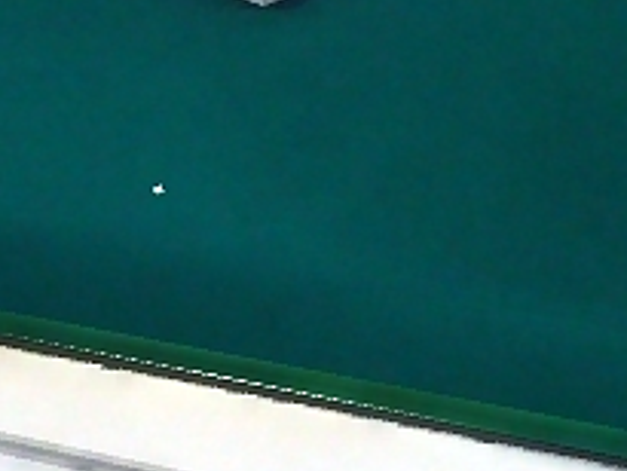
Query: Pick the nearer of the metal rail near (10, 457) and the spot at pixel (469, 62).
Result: The metal rail near (10, 457) is closer.
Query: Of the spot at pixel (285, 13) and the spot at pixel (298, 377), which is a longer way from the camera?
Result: Farther: the spot at pixel (285, 13)
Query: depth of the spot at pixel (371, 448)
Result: Estimated at 5.5 inches.
